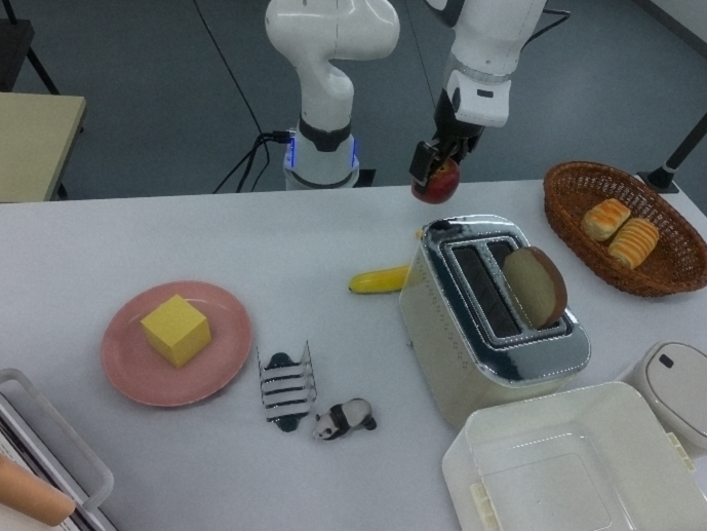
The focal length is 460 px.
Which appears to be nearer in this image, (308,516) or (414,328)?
(308,516)

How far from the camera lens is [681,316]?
819mm

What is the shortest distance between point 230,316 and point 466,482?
398mm

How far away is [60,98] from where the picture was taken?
1091 millimetres

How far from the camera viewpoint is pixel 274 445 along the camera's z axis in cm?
59.1

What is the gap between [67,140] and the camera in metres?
1.007

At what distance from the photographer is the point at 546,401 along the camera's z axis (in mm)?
544

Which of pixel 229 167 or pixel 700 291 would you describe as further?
pixel 229 167

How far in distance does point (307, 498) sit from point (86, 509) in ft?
0.838

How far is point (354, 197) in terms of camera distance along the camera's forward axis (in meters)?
0.902

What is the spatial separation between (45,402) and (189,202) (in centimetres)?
47.4

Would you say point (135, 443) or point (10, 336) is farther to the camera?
point (10, 336)

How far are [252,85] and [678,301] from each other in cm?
222.7

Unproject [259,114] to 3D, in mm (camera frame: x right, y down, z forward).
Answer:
(-473, -756, 2303)

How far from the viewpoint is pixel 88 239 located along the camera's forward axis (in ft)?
2.479

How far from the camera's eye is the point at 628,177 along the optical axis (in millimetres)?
943

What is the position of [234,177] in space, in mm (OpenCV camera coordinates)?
(-517, -384, 1997)

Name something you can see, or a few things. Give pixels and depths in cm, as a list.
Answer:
- pink plate [133, 369]: 62.5 cm
- toaster [463, 368]: 53.6 cm
- silver metal rack [275, 362]: 65.8 cm
- white open box [531, 476]: 60.2 cm
- red apple [441, 180]: 72.4 cm
